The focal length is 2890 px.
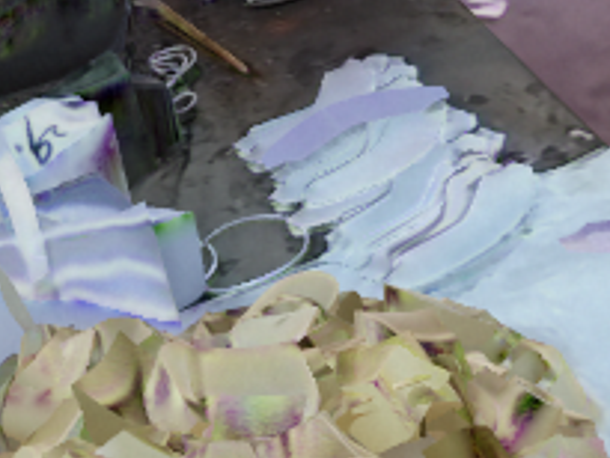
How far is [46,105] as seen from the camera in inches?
62.01

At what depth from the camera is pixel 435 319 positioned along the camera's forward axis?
51.83 inches

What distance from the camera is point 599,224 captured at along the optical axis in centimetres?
152.2

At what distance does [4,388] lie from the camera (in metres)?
1.402

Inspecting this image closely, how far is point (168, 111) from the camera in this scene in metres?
1.683

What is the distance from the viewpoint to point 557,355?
1387 millimetres

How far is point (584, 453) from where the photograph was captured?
1265 millimetres

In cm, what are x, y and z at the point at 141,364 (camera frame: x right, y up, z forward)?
(-7.0, -5.8, 124.8)

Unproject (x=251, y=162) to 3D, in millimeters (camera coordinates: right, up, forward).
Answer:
(-30, 38, 1651)

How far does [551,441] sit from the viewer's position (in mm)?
1258

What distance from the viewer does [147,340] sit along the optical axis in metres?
1.305

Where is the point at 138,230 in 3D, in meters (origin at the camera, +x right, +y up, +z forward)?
(-0.086, -0.001, 1.502)
